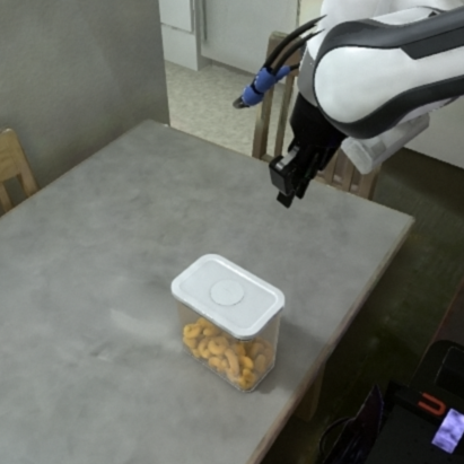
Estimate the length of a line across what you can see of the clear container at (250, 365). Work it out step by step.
True size ≈ 15.4 cm
Edges: (183, 341), (275, 353)
Size in pixels = √((275 - 183)² + (353 - 341)²) = 93 px
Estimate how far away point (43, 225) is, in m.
1.178
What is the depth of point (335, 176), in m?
2.542
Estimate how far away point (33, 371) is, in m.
0.911
